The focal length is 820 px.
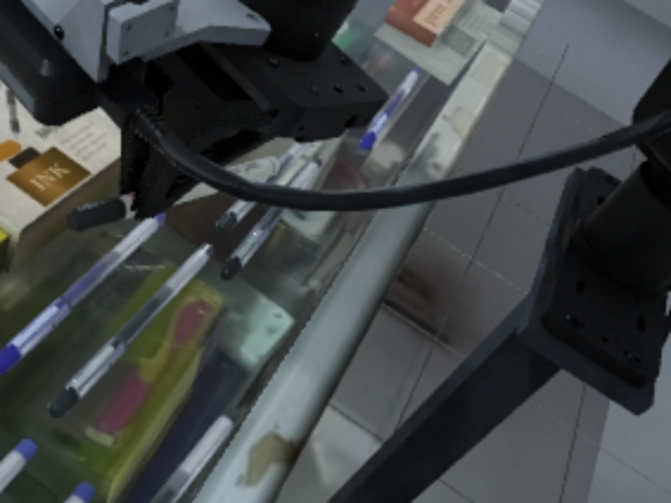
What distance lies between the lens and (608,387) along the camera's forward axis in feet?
1.644

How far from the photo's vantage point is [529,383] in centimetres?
62.5

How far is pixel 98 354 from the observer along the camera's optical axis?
35.1 centimetres

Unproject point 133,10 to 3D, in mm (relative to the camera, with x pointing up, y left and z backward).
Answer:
(61, 51, -203)

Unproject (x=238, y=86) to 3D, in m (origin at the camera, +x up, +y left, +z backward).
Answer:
(0.058, 0.035, -0.287)

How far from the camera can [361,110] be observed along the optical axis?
0.980 ft

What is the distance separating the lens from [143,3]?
8.42 inches

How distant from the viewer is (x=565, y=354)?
49.9 cm

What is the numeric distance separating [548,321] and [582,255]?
74 mm

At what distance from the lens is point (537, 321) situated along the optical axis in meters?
0.504

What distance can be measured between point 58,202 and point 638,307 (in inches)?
14.22

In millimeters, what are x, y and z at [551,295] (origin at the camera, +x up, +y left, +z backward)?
(-26, -124, -515)

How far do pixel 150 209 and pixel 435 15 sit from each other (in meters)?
0.494

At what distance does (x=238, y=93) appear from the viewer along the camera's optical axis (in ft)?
0.928

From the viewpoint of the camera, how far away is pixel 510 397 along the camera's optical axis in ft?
2.091
